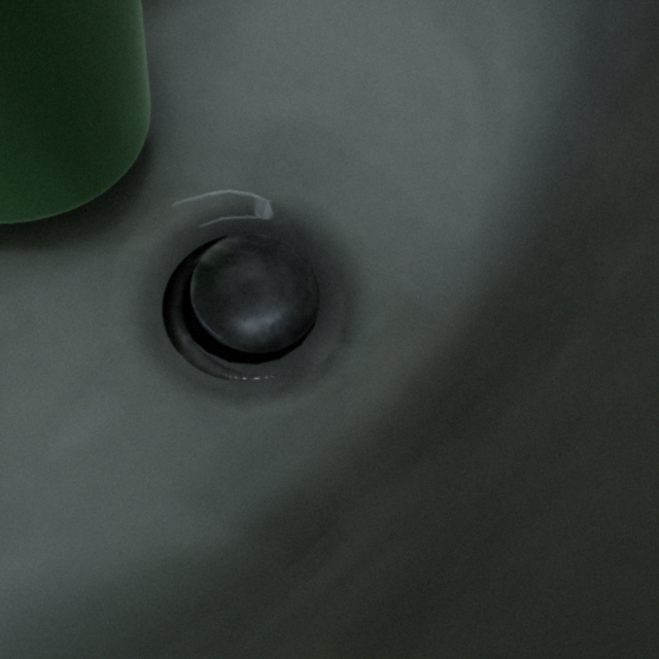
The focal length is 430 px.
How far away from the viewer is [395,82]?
0.496ft

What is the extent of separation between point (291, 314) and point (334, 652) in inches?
2.99

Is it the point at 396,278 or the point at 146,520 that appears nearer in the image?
the point at 146,520

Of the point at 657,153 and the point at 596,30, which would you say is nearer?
the point at 657,153

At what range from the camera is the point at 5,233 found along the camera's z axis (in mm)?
112

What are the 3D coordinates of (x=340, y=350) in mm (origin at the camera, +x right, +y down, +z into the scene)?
(3, 6, 123)

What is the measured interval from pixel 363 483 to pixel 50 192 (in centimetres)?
9.3

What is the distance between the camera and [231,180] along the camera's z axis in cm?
13.5

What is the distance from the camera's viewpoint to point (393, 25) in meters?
0.159

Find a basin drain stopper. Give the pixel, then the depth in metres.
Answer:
(244, 299), 0.116 metres

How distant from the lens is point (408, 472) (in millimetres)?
92

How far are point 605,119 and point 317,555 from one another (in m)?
0.144

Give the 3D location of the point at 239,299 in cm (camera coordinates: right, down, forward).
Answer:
(-2.4, -0.8, 11.6)

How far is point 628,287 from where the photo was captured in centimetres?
9.5

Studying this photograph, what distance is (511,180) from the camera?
0.137 metres

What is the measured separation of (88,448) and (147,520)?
0.022 m

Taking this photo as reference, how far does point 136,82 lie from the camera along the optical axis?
0.096 meters

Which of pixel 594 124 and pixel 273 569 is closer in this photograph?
pixel 273 569
